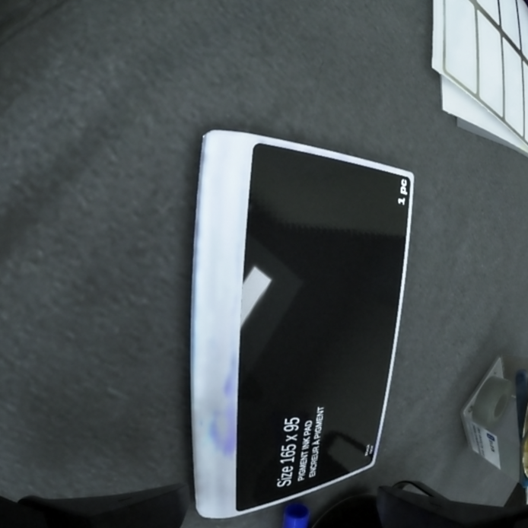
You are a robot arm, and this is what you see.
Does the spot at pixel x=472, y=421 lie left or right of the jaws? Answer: right
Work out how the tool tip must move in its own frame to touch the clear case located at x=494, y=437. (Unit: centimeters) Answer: right 18.2 cm; down 4.4 cm; forward 13.3 cm
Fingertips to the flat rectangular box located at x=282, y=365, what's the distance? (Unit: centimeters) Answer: 6.1 cm
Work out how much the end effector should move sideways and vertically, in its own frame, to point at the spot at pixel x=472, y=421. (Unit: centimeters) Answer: right 16.9 cm; down 3.4 cm
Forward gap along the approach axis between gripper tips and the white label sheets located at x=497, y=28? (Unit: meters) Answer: 0.112 m
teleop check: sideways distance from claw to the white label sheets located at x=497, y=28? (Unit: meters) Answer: right 0.205 m
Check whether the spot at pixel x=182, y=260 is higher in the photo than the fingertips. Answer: yes
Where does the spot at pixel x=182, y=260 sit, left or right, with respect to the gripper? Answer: left
